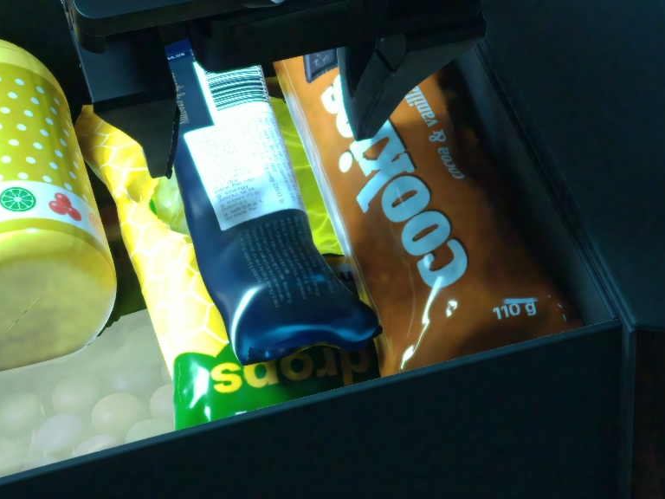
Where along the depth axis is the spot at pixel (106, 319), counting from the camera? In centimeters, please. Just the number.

81.0

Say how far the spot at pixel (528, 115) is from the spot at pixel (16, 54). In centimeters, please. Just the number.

15.6

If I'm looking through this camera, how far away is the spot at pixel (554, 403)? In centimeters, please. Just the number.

74.4

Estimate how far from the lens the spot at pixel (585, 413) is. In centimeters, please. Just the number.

75.0

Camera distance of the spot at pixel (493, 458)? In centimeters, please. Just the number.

75.2

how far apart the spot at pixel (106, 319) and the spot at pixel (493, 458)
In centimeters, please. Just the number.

12.4

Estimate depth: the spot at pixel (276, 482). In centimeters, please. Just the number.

73.4

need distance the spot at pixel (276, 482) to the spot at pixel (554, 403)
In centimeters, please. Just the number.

7.4

